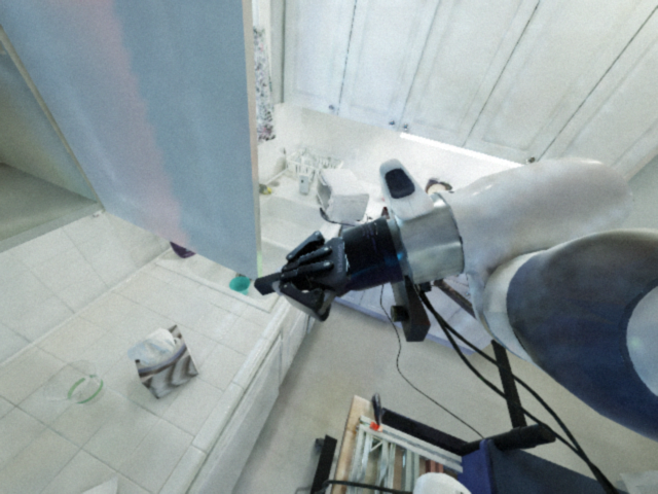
Of the striped tissue box at (179, 364) and the point at (469, 36), the shallower in depth is the striped tissue box at (179, 364).
Taking depth into account, the striped tissue box at (179, 364) and the point at (283, 137) are one hundred fifty-one centimetres apart.
The point at (314, 418) is more remote from the camera than the point at (585, 106) by thirty-seven centimetres.
Of the two, the point at (306, 483) and the point at (554, 303), the one nearest the camera is the point at (554, 303).
